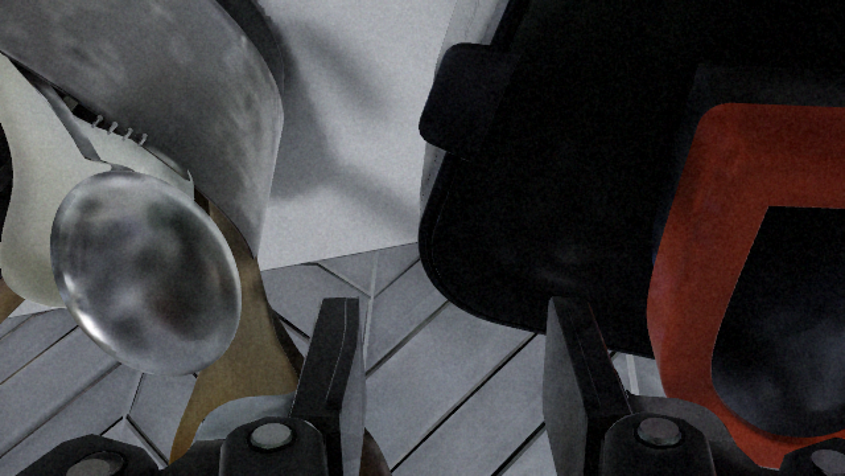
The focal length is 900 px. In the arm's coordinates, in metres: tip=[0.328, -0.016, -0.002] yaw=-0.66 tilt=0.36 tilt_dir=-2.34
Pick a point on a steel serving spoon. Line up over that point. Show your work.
Steel serving spoon: at (135, 234)
Where the gripper would land: (457, 103)
Offset right in the picture ≈ -0.092 m
Offset up in the picture ≈ -0.060 m
Picture right, in the arm's axes = (cos(yaw), sin(yaw)) = (cos(-0.66), sin(-0.66)) = (0.790, -0.613)
Picture up, in the arm's axes = (-sin(yaw), cos(yaw)) = (0.613, 0.790)
Move = offset right * picture right + offset up * picture up = -0.092 * (0.790, -0.613) + (-0.060) * (0.613, 0.790) = (-0.109, 0.009) m
Goal = tip + move = (0.328, -0.016) + (-0.109, 0.009) = (0.219, -0.007) m
Distance to move = sqrt((-0.109)^2 + 0.009^2) = 0.109 m
Lined up already (within 0.02 m)? 0.109 >= 0.02, so no
